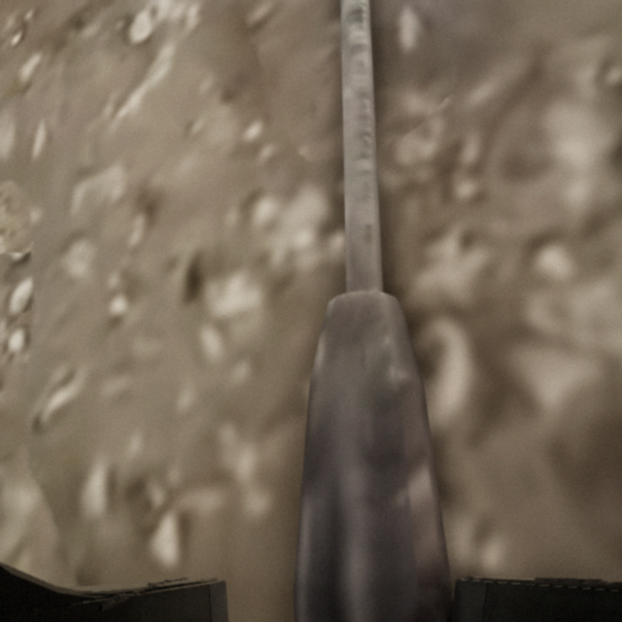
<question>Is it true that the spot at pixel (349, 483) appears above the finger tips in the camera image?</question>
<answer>Yes</answer>
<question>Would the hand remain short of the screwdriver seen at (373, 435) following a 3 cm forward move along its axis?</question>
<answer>No</answer>
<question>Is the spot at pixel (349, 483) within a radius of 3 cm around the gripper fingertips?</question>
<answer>Yes</answer>
